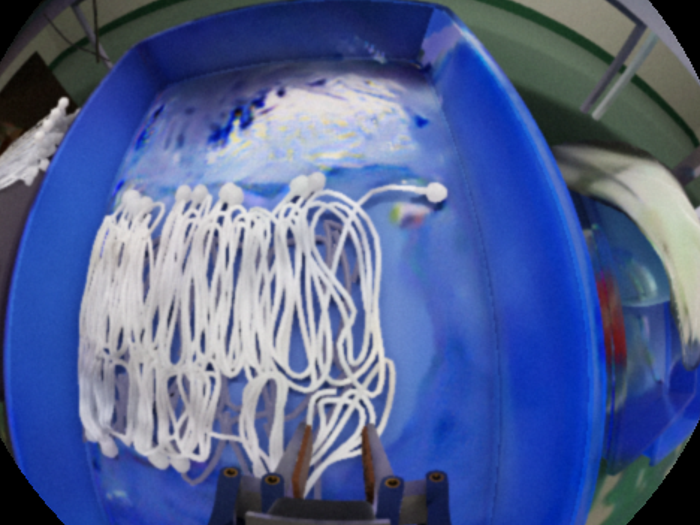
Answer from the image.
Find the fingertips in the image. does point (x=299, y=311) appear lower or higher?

Higher

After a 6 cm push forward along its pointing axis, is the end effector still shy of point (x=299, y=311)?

No

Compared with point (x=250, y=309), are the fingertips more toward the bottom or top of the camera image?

Bottom

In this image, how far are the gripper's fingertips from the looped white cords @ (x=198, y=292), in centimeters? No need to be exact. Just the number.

13

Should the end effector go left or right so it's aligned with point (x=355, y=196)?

right

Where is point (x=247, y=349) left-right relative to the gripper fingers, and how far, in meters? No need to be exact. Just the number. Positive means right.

-0.06

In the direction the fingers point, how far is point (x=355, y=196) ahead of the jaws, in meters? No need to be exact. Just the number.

0.05

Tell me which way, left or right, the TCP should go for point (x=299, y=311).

left

